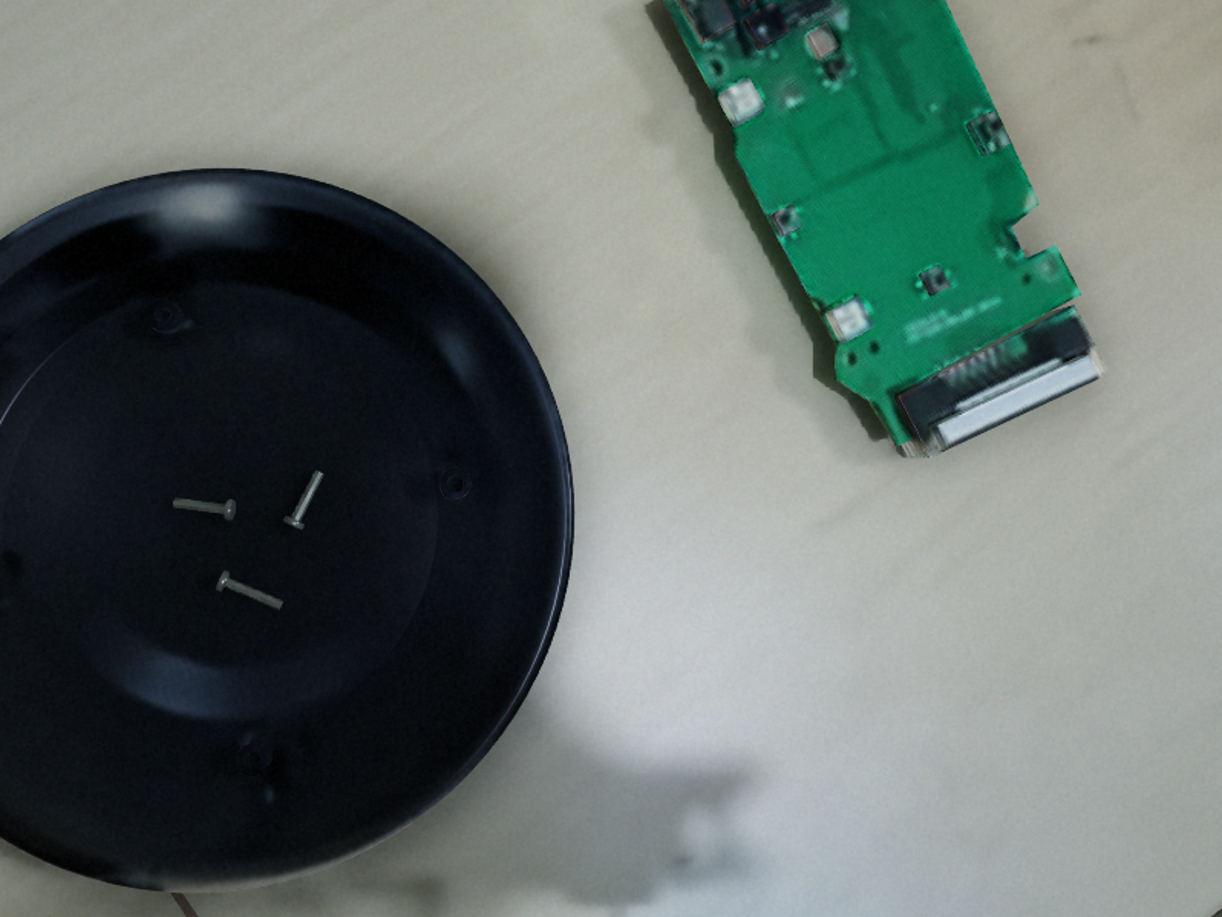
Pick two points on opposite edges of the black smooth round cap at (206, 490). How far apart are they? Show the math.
True size ≈ 15.0 cm
Endpoints: (206, 168), (206, 892)
Size in pixels = 892 - 168 = 724 px
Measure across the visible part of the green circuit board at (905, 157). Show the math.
True size ≈ 5.7 cm
Endpoints: (768, 221), (998, 115)
Size in pixels = √((998 - 768)² + (221 - 115)²) = 253 px
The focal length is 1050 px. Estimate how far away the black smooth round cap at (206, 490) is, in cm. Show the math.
Depth = focal length · true size / size in pixels = 1050 · 15.0 / 724 = 21.8 cm
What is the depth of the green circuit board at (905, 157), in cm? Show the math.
Depth = focal length · true size / size in pixels = 1050 · 5.7 / 253 = 23.7 cm
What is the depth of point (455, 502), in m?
0.229
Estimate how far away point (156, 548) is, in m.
0.227
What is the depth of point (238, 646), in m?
0.226
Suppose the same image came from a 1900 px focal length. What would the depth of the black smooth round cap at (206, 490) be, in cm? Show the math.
Depth = focal length · true size / size in pixels = 1900 · 15.0 / 724 = 39.4 cm
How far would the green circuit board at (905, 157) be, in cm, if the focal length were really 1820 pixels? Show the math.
Depth = focal length · true size / size in pixels = 1820 · 5.7 / 253 = 41.0 cm
